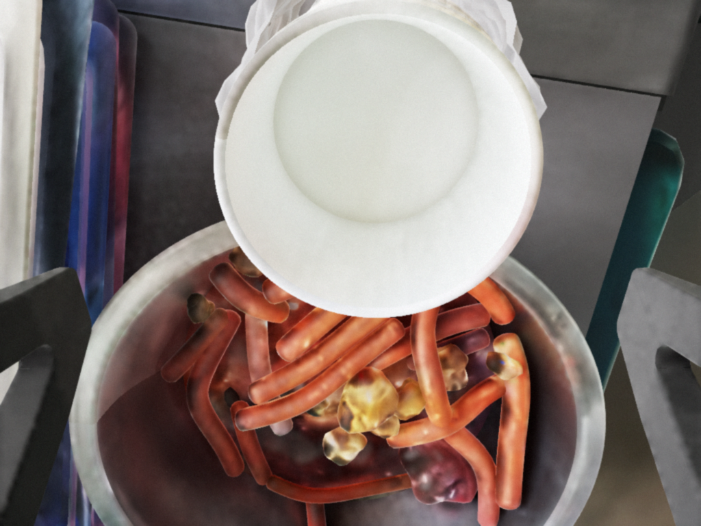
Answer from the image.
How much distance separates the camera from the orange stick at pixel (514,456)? 479 millimetres.
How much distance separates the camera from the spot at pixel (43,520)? 528 millimetres.
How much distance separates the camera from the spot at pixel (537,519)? 475 millimetres.
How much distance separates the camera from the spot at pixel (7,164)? 294 millimetres.
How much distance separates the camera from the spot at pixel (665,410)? 101 millimetres.
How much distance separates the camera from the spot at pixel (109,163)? 392 millimetres.
